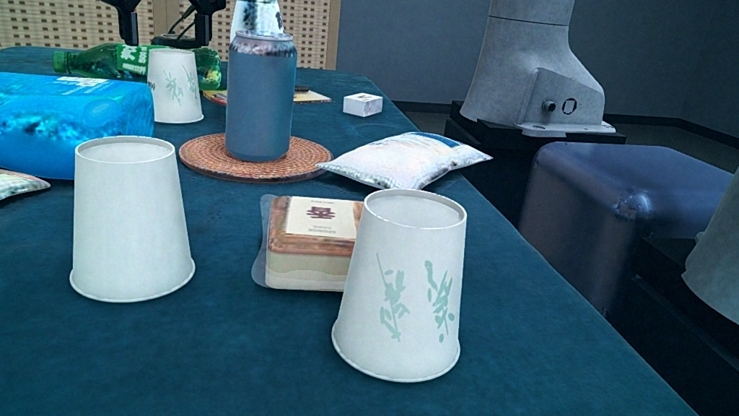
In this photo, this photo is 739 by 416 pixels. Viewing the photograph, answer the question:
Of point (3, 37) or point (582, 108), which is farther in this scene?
point (3, 37)

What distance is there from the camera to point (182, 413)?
0.783ft

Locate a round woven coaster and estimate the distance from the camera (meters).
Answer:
(200, 149), 0.561 meters

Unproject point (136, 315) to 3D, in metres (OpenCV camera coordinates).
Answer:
(-0.130, 0.060, 0.301)

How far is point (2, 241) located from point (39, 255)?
0.034 metres

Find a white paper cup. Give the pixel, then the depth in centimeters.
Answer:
(173,81), 65.1 centimeters

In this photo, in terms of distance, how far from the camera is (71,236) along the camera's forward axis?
0.376 meters

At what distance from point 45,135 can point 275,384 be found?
0.305 m

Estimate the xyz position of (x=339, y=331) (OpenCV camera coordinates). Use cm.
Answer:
(-1.6, 6.6, 29.0)

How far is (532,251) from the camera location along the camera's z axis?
43.3 cm

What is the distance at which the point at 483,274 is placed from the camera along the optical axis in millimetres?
388

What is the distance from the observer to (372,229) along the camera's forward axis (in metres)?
0.261

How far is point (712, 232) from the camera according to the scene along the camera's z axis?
0.358 m

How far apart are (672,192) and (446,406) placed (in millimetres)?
384

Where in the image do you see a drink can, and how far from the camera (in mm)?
(265,55), 497 mm

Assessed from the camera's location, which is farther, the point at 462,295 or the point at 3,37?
the point at 3,37

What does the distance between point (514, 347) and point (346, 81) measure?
33.58 inches

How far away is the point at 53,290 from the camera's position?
314 millimetres

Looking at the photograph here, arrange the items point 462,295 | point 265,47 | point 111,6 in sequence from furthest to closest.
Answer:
point 111,6 > point 265,47 > point 462,295

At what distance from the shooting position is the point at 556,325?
33.6 cm
